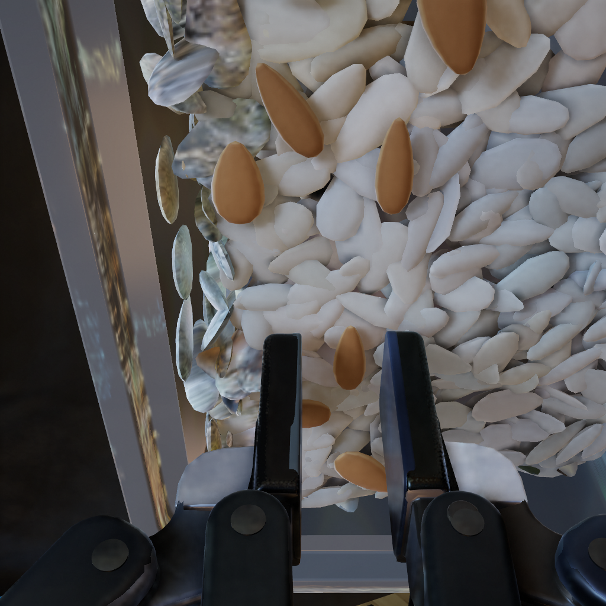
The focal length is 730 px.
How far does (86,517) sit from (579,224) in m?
0.21

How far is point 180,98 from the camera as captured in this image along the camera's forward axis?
10.6cm

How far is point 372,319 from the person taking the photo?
14.4 centimetres

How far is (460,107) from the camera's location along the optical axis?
0.394 ft

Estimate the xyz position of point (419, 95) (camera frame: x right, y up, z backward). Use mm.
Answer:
(19, 33, -117)

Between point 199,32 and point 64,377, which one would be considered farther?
point 64,377

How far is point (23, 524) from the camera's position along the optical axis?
0.901ft

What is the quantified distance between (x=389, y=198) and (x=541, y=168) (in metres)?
0.03

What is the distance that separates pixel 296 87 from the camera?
0.12 metres

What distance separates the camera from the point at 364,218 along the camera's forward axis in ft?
0.42

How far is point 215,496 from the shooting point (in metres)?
0.11

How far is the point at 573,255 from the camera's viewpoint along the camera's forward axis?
14.5cm

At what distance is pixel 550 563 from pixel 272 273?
0.07 meters

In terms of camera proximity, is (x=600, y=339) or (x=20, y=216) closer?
(x=600, y=339)

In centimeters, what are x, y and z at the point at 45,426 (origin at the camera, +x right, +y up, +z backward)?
(-8.4, -4.1, -24.0)

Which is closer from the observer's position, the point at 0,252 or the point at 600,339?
the point at 600,339

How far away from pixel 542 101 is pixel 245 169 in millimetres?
50
